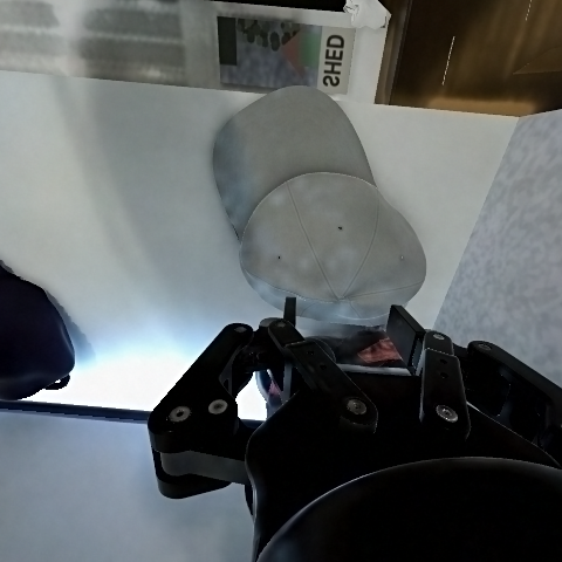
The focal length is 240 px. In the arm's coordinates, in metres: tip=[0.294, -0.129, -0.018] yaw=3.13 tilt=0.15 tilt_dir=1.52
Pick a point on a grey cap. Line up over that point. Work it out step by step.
Grey cap: at (269, 159)
Spot straight below the gripper: (335, 284)
Error right in the image: about -0.068 m
Error up in the image: about 0.087 m
Image right, in the arm's axes = (cos(yaw), sin(yaw)) = (cos(3.13), sin(3.13)) = (-1.000, 0.012)
Image up, in the arm's axes = (-sin(yaw), cos(yaw)) = (-0.012, -1.000)
Move = error right * image right + error up * image up = -0.068 * (-1.000, 0.012) + 0.087 * (-0.012, -1.000) = (0.067, -0.088) m
Target = tip + move = (0.294, -0.129) + (0.067, -0.088) = (0.361, -0.217) m
Length of the move = sqrt(0.067^2 + (-0.088)^2) = 0.111 m
Lined up to begin with (within 0.02 m)? 0.111 >= 0.02, so no
